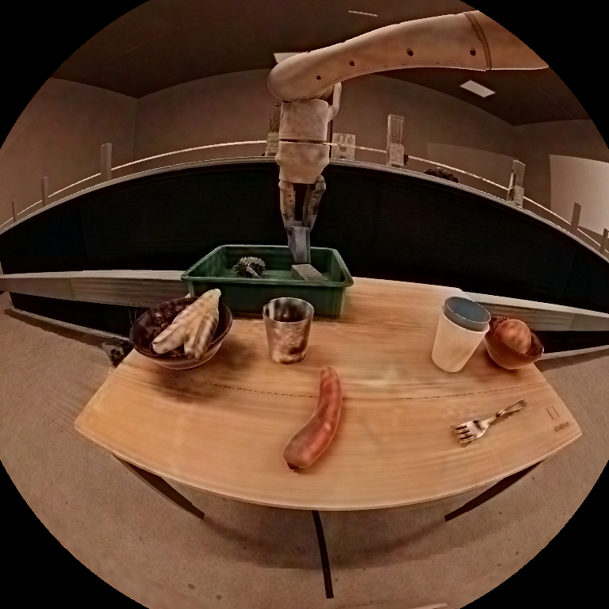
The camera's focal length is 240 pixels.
depth reading for the metal cup at column 280, row 325: 29.8 centimeters
the metal fork at column 484, row 424 range from camera: 22.2 centimeters
camera range to the grey block at column 298, row 239: 40.6 centimeters
